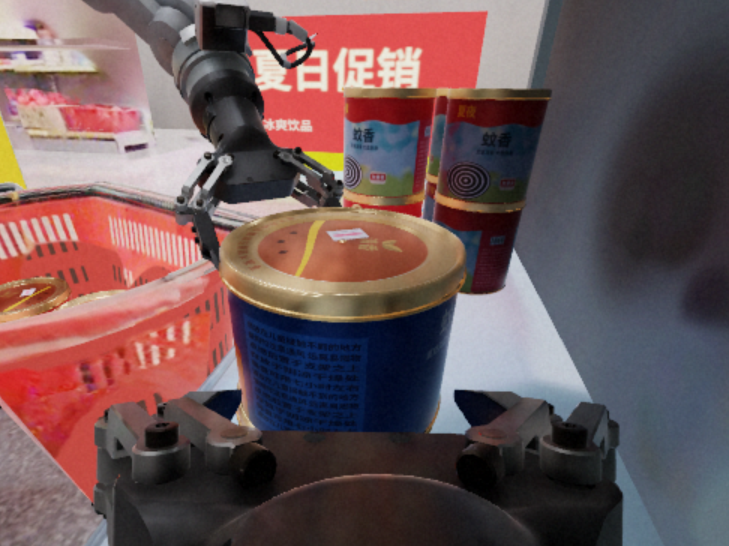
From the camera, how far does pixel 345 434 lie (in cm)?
9.3

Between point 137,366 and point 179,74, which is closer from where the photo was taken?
point 179,74

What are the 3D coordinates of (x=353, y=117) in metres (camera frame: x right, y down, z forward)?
(-0.019, -0.217, 0.557)

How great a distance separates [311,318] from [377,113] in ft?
1.443

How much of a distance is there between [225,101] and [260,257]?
0.202 m

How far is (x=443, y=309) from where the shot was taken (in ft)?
0.637

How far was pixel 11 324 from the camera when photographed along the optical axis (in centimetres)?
27.6

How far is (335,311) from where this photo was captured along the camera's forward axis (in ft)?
0.538

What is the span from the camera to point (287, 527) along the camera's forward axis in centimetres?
3.8

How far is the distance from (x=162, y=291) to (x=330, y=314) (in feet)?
0.854

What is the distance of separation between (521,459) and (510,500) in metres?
0.010

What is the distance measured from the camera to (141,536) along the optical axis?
0.183 ft

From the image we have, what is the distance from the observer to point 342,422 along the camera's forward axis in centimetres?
19.3

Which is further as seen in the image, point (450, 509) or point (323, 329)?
point (323, 329)

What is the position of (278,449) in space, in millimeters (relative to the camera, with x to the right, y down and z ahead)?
(-19, 39, 82)

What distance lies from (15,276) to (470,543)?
2.815 feet

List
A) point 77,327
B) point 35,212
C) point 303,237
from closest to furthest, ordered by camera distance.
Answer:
1. point 303,237
2. point 77,327
3. point 35,212

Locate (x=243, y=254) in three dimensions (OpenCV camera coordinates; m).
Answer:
(-0.065, -0.010, 0.203)

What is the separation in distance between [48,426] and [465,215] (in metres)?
0.562

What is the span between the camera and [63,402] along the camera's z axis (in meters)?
0.348

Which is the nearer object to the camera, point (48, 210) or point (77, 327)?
point (77, 327)

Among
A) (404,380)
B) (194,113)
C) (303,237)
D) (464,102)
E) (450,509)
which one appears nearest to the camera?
(450,509)

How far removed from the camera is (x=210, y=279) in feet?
1.341
